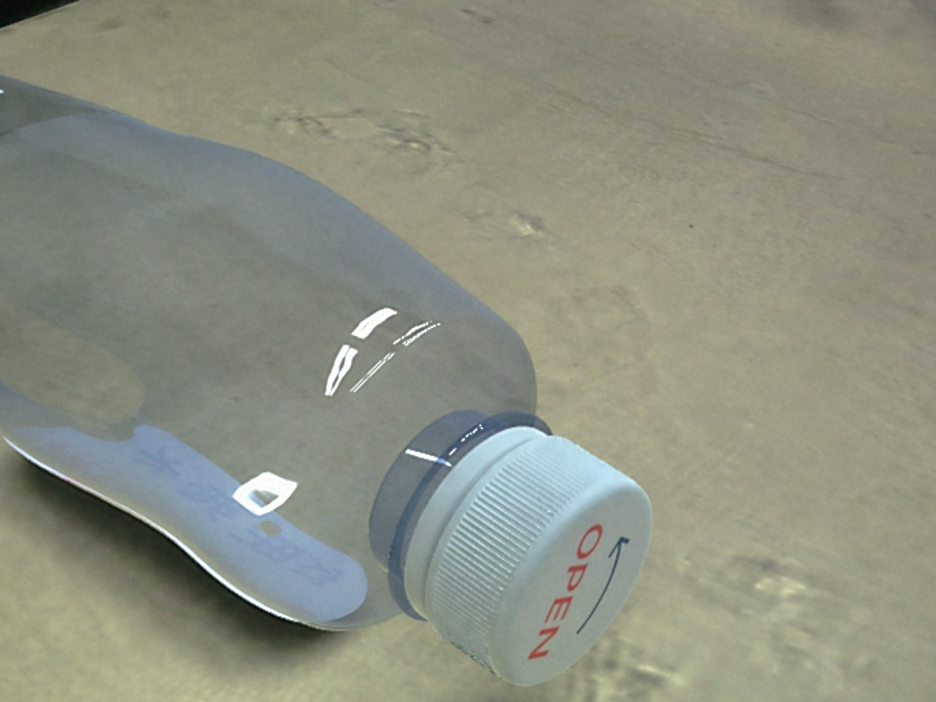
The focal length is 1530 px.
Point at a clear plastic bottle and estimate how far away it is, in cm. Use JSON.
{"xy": [161, 357], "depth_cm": 20.9}
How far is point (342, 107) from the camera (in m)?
0.41
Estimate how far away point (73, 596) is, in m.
0.23
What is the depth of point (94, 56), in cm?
41.6
